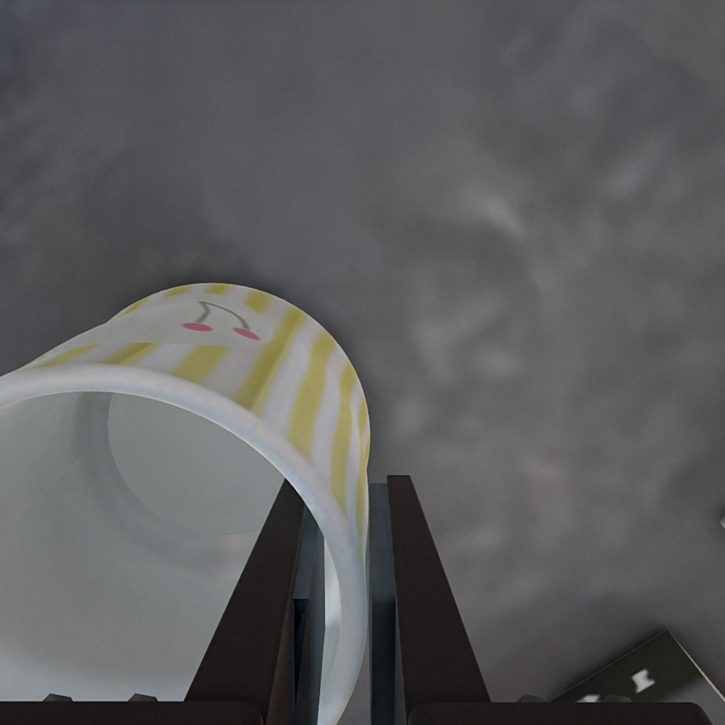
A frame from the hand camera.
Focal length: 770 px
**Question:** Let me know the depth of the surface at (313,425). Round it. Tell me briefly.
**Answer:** Around 13 centimetres.

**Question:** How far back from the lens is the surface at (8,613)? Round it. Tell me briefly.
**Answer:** Depth: 15 centimetres.

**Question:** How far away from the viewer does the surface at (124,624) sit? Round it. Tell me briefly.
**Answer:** 17 centimetres from the camera.

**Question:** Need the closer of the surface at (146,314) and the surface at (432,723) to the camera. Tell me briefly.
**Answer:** The surface at (432,723) is in front.

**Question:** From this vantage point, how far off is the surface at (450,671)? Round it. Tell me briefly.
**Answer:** I'd say 8 centimetres.

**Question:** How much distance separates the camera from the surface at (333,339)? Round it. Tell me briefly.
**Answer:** The surface at (333,339) sits about 19 centimetres away.

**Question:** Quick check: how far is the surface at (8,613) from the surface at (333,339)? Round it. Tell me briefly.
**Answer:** Somewhere around 9 centimetres.

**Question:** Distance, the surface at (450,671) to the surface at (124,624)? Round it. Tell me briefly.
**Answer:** 11 centimetres

